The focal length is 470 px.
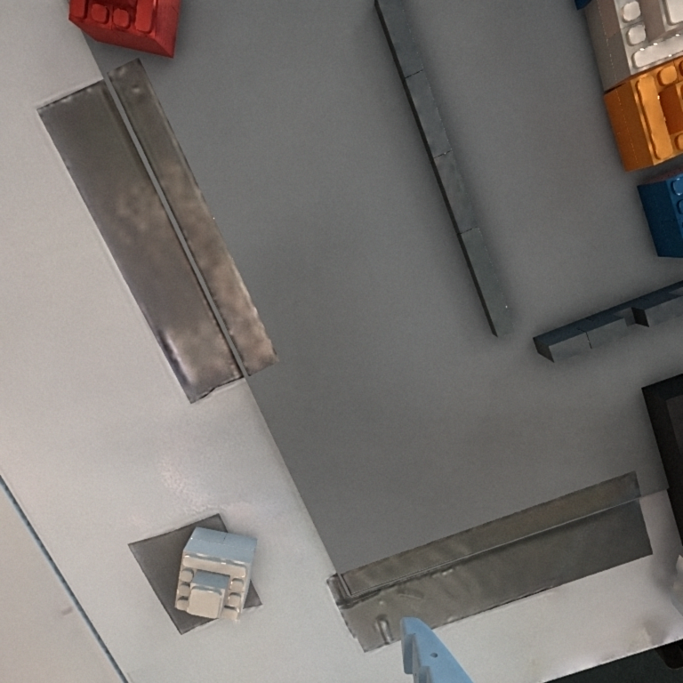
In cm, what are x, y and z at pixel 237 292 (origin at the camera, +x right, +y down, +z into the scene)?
(-4.6, -2.2, 21.1)

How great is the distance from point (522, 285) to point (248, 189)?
0.126 m

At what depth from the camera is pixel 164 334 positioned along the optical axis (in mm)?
219

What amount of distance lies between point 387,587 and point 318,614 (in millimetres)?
40

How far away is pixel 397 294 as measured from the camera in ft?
0.689

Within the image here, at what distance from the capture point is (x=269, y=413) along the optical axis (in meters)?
0.223

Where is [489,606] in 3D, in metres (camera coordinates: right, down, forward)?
(0.077, 0.138, 0.245)

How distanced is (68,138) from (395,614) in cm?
27.6

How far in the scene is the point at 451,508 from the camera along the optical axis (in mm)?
231

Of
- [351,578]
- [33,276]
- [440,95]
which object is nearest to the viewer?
[440,95]

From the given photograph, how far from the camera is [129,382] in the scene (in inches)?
8.86

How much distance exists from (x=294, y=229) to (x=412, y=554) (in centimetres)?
16.8

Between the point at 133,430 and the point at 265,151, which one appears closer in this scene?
the point at 265,151

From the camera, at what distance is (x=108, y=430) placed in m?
0.230

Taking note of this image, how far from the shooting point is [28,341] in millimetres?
222

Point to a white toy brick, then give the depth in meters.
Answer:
(223, 586), 0.215 meters

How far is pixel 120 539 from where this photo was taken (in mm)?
243

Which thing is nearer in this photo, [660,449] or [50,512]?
[660,449]
